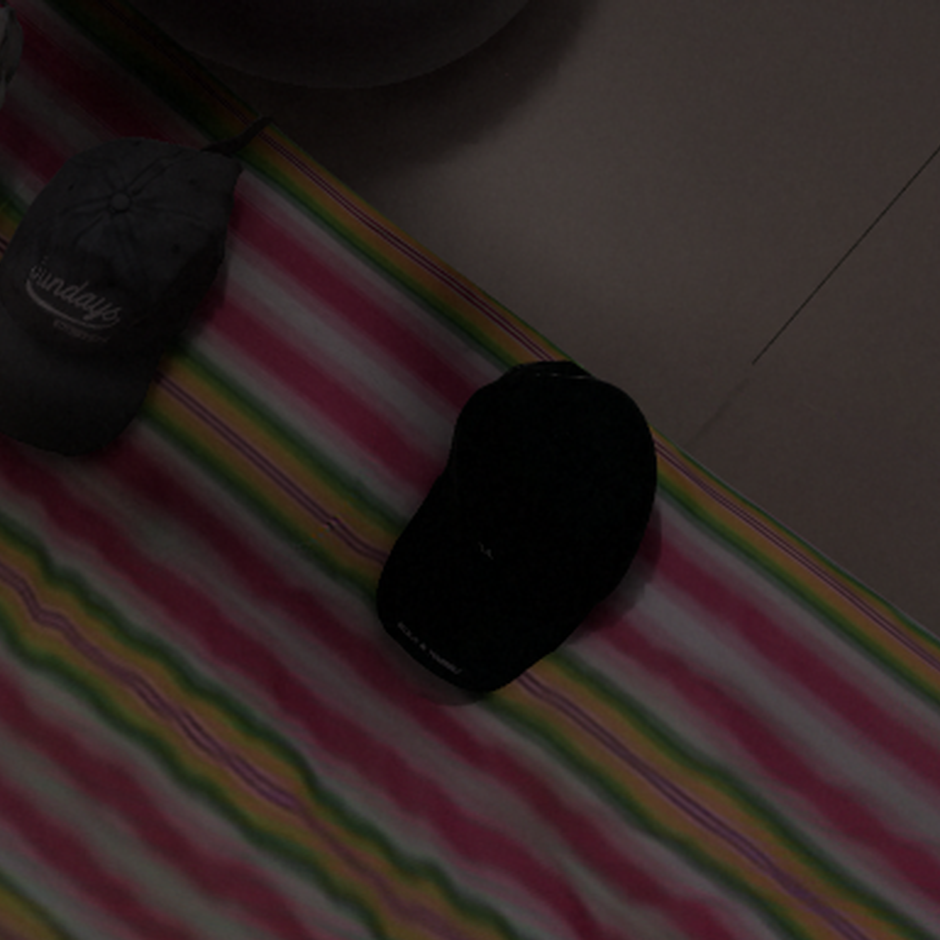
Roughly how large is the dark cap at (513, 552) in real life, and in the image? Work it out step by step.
True span: about 26.4 cm
Edge pixels: (449, 681), (600, 378)
Span in the image = sqrt((600 - 449)^2 + (681 - 378)^2) = 339 px
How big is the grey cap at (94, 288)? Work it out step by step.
True span: about 27.3 cm
Edge pixels: (8, 437), (179, 144)
Span in the image = sqrt((179 - 8)^2 + (437 - 144)^2) = 339 px
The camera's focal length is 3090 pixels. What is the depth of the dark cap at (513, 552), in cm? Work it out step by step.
Distance from the camera = focal length * true span / span in the image = 3090 * 26.4 / 339 = 240.6 cm
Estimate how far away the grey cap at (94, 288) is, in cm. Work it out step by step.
Distance from the camera = focal length * true span / span in the image = 3090 * 27.3 / 339 = 248.8 cm
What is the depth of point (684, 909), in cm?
240.7
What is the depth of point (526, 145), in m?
3.07
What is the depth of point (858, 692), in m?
2.44
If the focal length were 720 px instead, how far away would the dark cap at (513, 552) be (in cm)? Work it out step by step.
Distance from the camera = focal length * true span / span in the image = 720 * 26.4 / 339 = 56.1 cm
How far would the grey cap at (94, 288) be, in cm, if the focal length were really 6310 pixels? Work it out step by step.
Distance from the camera = focal length * true span / span in the image = 6310 * 27.3 / 339 = 508.2 cm
